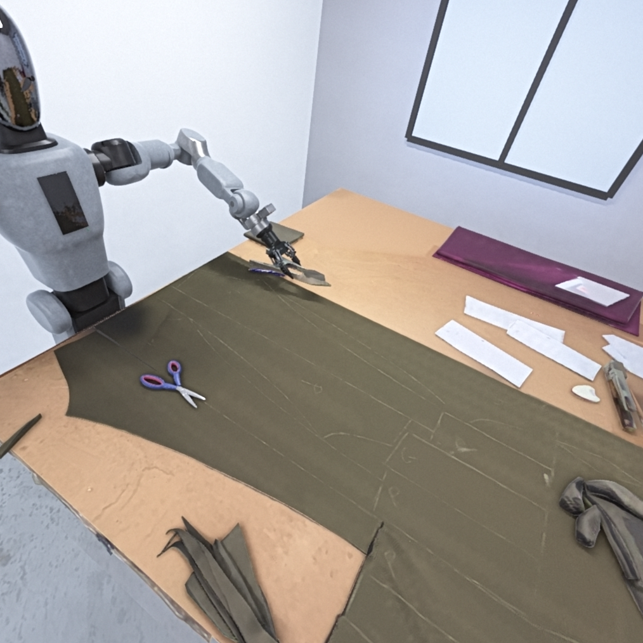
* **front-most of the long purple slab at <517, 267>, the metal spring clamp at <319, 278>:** the metal spring clamp
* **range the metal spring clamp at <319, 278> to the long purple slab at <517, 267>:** 94 centimetres
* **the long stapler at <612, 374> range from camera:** 114 centimetres
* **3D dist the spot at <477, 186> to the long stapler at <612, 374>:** 177 centimetres
